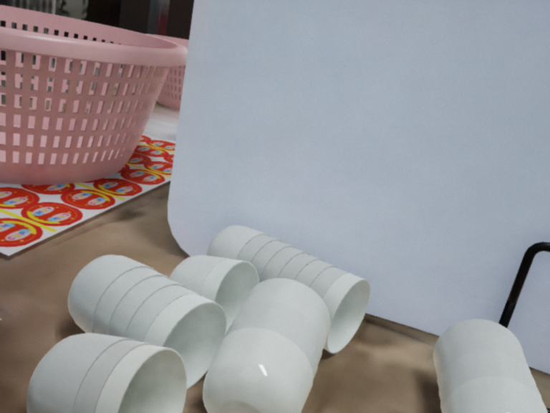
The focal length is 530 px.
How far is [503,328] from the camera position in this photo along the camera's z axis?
0.275 metres

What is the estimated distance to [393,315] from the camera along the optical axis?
0.351 m

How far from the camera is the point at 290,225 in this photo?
354 millimetres

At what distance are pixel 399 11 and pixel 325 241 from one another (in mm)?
147

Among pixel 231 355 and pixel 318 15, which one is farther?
pixel 318 15

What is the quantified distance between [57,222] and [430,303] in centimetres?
26.8

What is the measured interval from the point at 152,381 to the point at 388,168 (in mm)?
188

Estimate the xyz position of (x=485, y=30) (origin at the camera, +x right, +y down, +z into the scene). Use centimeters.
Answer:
(11.7, -9.8, 29.7)

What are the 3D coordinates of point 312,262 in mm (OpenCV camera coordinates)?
(22, 33, 309)

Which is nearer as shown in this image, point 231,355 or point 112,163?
point 231,355

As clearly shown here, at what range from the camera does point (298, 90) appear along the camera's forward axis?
0.331 m

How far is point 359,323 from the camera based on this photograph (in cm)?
32.0

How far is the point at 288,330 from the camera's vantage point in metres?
0.234

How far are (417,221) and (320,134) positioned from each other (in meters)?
0.082

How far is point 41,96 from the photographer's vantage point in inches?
15.90

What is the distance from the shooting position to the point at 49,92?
40.5 centimetres

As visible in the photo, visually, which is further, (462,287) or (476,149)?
(462,287)
